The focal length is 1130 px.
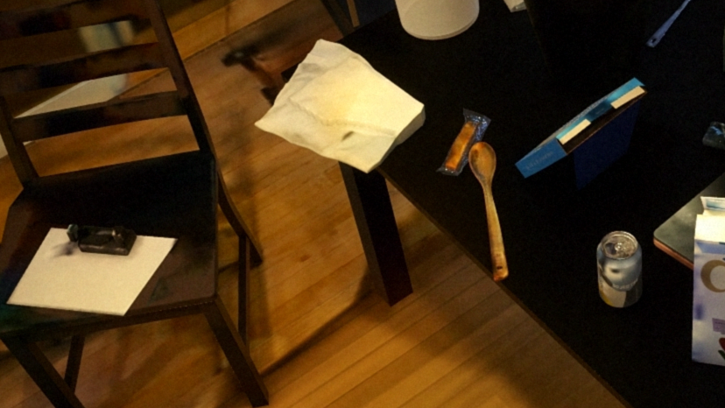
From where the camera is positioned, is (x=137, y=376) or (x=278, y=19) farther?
(x=278, y=19)

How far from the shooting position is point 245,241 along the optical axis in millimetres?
2829

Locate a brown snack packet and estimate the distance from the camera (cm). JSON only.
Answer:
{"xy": [461, 147], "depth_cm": 200.1}

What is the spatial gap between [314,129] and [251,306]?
866mm

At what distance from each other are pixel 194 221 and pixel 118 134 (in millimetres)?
1053

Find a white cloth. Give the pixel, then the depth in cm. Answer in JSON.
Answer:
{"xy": [359, 132], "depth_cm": 209.2}

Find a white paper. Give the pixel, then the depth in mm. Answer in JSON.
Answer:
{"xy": [52, 282], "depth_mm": 2422}

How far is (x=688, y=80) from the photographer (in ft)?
6.71

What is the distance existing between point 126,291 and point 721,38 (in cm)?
129.3

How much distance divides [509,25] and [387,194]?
0.51 metres

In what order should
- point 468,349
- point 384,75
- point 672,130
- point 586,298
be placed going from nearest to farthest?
point 586,298 → point 672,130 → point 384,75 → point 468,349

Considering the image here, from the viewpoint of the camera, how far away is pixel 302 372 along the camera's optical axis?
2.70 metres

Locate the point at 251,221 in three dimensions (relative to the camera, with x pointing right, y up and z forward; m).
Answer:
(-0.300, -0.046, 3.072)

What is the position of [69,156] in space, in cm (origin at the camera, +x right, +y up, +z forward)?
(-87.4, 14.3, 339.7)

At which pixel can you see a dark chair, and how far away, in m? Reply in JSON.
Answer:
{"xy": [154, 190], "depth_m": 2.560}

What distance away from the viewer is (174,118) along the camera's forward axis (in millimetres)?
3425

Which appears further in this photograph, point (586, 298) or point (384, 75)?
point (384, 75)

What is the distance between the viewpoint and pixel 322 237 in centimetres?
298.2

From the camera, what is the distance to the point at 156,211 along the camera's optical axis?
251.2 cm

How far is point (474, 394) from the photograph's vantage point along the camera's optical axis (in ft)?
8.42

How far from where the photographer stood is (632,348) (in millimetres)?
1680
